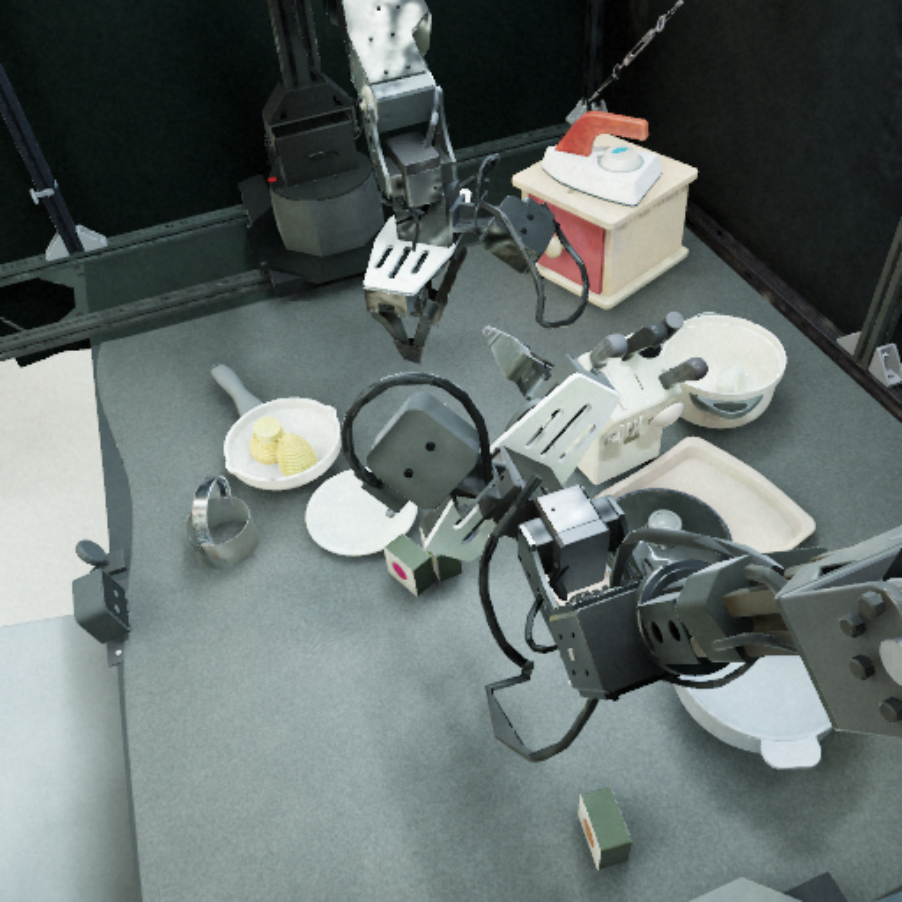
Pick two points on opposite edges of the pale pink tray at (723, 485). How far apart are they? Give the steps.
Real size ≈ 14.9 cm
Edge pixels: (644, 466), (813, 522)
Size in the image = √((813 − 644)² + (522 − 466)²) = 178 px
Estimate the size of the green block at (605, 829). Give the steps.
Real size ≈ 4.9 cm
Edge pixels: (592, 791), (617, 864)
Size in the image = √((617 − 592)² + (864 − 791)²) = 77 px
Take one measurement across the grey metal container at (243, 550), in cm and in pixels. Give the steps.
Real size ≈ 5.7 cm
Edge pixels: (188, 537), (248, 507)
Size in the image = √((248 − 188)² + (537 − 507)²) = 67 px
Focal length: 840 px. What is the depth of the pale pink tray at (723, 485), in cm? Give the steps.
Distance = focal length × real size ÷ size in the image = 840 × 14.9 ÷ 178 = 70.3 cm
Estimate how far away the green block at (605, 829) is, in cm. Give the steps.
Distance = focal length × real size ÷ size in the image = 840 × 4.9 ÷ 77 = 53.5 cm
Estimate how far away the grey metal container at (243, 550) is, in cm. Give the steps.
Distance = focal length × real size ÷ size in the image = 840 × 5.7 ÷ 67 = 71.5 cm
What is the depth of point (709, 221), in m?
1.02
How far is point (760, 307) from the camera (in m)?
0.93
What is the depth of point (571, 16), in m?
1.13
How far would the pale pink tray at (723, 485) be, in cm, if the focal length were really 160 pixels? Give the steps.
Distance = focal length × real size ÷ size in the image = 160 × 14.9 ÷ 178 = 13.4 cm
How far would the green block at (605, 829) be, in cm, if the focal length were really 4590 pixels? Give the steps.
Distance = focal length × real size ÷ size in the image = 4590 × 4.9 ÷ 77 = 292.1 cm
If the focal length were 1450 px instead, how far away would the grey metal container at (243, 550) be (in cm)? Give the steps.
Distance = focal length × real size ÷ size in the image = 1450 × 5.7 ÷ 67 = 123.4 cm
